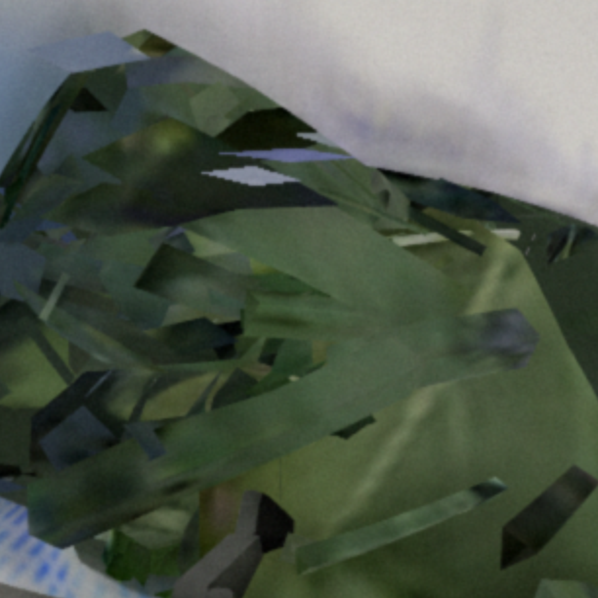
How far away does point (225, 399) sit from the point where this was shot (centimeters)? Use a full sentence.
The depth of point (225, 399) is 10.6 cm.
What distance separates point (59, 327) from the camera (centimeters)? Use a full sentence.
Point (59, 327) is at a depth of 8.8 cm.
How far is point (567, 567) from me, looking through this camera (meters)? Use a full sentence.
Measured from the camera, point (567, 567) is 0.070 m away.
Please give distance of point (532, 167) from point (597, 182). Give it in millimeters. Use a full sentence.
distance from point (532, 167) to point (597, 182) is roughly 29 mm
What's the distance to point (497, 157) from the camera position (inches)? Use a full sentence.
Looking through the camera, point (497, 157) is about 2.6 in away.
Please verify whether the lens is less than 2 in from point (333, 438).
no
